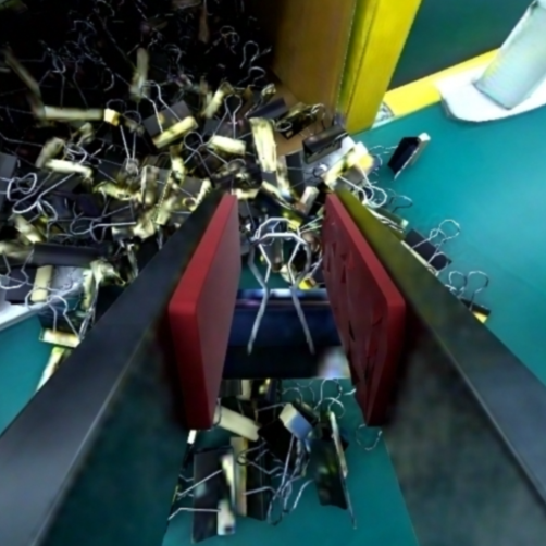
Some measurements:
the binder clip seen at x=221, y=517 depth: 209 millimeters
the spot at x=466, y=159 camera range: 301 millimeters
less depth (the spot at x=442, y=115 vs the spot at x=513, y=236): the spot at x=513, y=236
